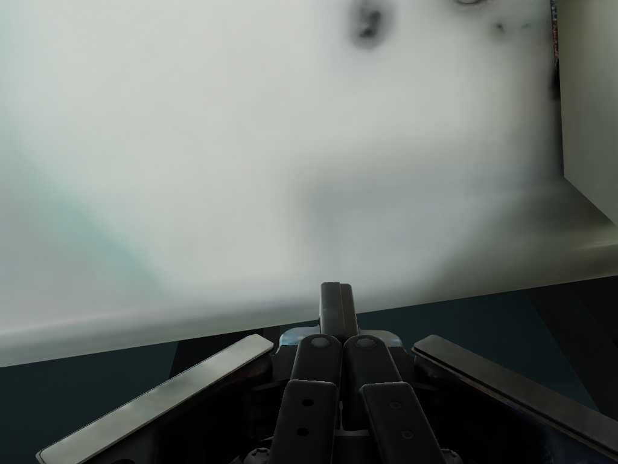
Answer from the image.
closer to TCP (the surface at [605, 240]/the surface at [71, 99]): The surface at [71, 99].
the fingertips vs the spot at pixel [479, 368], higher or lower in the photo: Higher.
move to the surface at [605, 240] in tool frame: 208 mm to the right, 58 mm down, 205 mm forward.
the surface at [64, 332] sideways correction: 201 mm to the left.
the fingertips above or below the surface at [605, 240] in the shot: Below.
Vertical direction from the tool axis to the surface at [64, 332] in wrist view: Down.
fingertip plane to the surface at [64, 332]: 206 mm.
